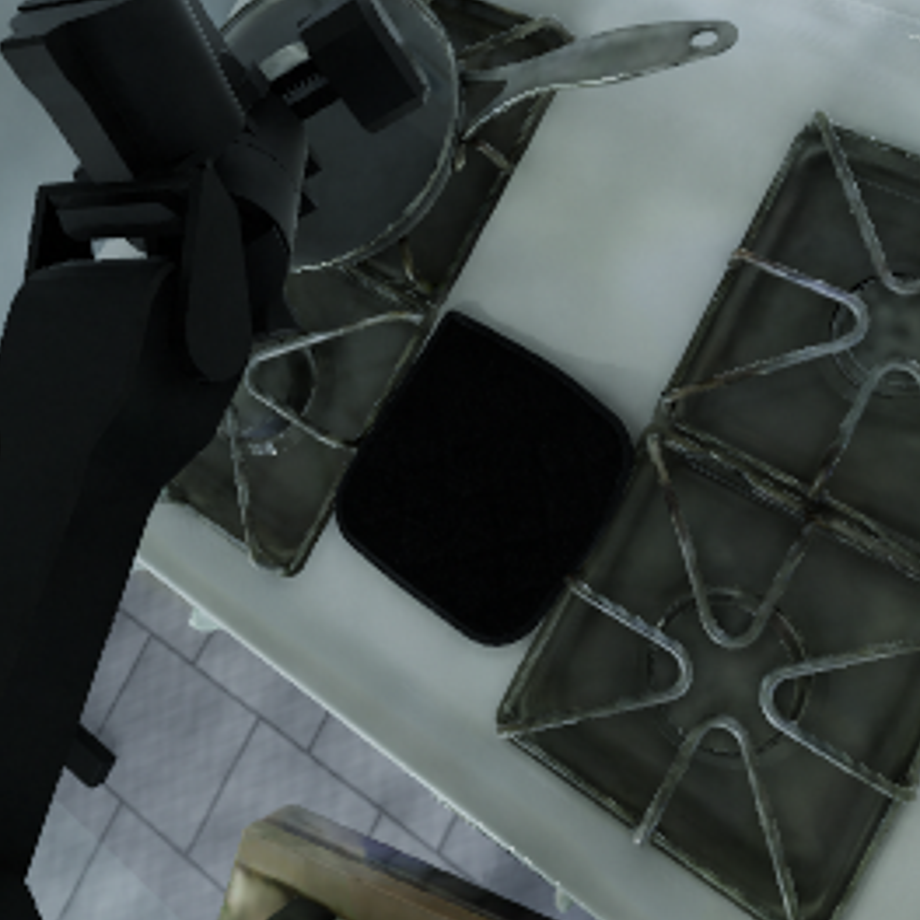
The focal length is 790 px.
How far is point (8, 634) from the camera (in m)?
0.231
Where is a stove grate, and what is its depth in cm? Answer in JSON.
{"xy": [851, 302], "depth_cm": 45.1}
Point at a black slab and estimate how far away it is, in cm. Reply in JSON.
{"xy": [491, 554], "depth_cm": 51.5}
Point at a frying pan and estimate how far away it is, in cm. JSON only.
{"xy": [561, 75], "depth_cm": 44.7}
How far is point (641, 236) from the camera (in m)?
0.531
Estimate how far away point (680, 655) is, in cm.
44.4
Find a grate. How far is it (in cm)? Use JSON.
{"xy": [659, 802], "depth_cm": 43.4}
